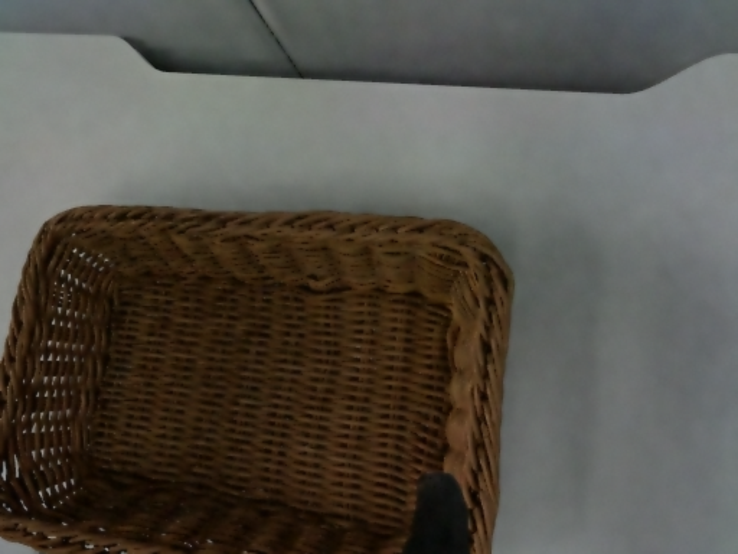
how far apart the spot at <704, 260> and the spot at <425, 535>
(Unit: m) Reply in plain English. The real-world distance between the spot at <704, 260> and the spot at <425, 535> is approximately 0.309 metres.
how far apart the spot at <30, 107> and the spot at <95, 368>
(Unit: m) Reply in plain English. The real-world distance between the spot at <30, 107> and the spot at <95, 368> is approximately 0.233 metres.
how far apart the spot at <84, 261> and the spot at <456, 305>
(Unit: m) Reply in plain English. The real-world distance between the spot at <84, 261> and the spot at <456, 305> is approximately 0.241 metres.
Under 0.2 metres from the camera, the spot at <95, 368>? nope
